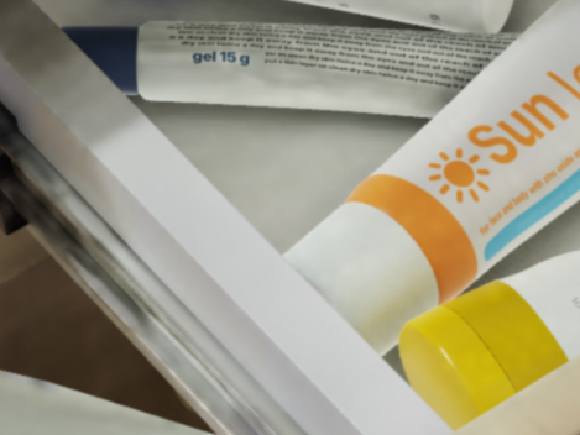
[request] From the camera, how far is the surface at (562, 109)?
[reply] 108.6 cm.
[request] How far is the surface at (387, 130) located from the surface at (419, 69)?
[reply] 1.8 cm.
[request] Which one is farther, camera-wise: the surface at (313, 434) or the surface at (63, 415)?
[reply] The surface at (313, 434).
